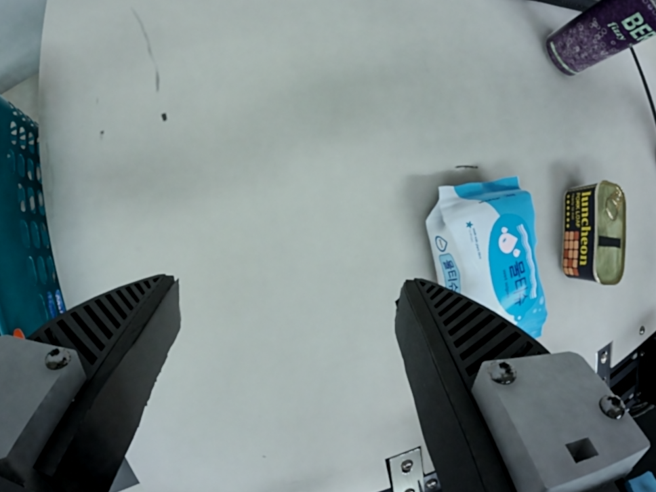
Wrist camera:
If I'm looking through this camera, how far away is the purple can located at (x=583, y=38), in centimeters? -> 23.7 centimeters
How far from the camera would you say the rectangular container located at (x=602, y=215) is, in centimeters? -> 25.2 centimeters
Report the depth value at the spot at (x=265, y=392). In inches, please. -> 10.1 inches
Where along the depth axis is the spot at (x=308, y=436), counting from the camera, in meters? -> 0.262 meters
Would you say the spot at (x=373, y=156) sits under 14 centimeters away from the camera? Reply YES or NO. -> NO
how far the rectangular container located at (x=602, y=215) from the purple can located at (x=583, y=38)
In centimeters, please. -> 18.1 centimeters
